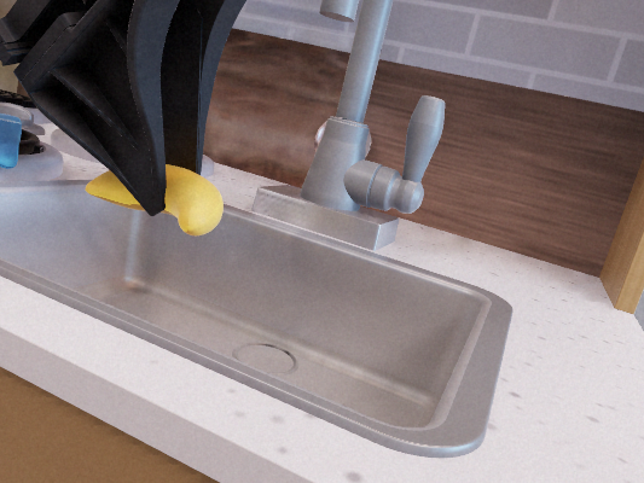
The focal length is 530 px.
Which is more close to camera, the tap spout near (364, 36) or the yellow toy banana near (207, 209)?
the yellow toy banana
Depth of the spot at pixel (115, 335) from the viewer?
about 15.7 centimeters
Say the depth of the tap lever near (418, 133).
about 33.3 centimeters
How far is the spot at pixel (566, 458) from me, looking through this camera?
about 14.8 centimeters
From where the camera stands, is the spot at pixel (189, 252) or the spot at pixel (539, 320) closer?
the spot at pixel (539, 320)
